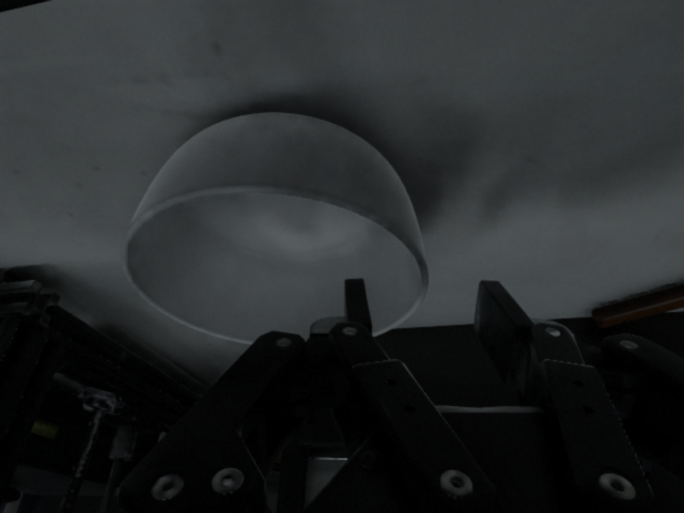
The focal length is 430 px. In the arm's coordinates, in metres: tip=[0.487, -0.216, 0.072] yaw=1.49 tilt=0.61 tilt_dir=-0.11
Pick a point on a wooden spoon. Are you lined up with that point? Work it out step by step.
Wooden spoon: pixel (623, 312)
Going straight down, the gripper lands at: (416, 277)
Error right in the image ≈ 0.143 m
Error up in the image ≈ -0.086 m
Image right, in the arm's axes = (cos(yaw), sin(yaw)) = (cos(1.49), sin(1.49)) = (0.081, 0.997)
Image up, in the arm's axes = (-sin(yaw), cos(yaw)) = (-0.997, 0.081)
Move = error right × image right + error up × image up = 0.143 × (0.081, 0.997) + (-0.086) × (-0.997, 0.081) = (0.097, 0.136) m
Target = tip + move = (0.487, -0.216) + (0.097, 0.136) = (0.584, -0.080) m
Distance to move = √(0.097² + 0.136²) = 0.167 m
Lined up (within 0.02 m)? 0.167 ≥ 0.02, so no
